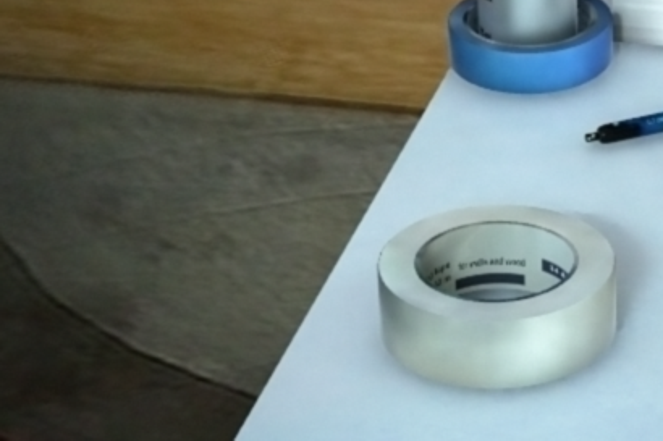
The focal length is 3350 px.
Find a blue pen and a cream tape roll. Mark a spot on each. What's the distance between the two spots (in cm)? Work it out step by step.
Blue pen: at (620, 133), depth ≈ 182.0 cm
Cream tape roll: at (523, 235), depth ≈ 166.7 cm
Difference across the image ≈ 7.3 cm
Depth difference = 182.0 - 166.7 = 15.3 cm
Straight-line distance = √(difference across the image² + depth difference²) = √(7.3² + 15.3²) = 17.0 cm
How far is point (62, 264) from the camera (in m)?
2.53
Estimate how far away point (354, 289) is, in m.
1.69
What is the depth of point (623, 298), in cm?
167.6
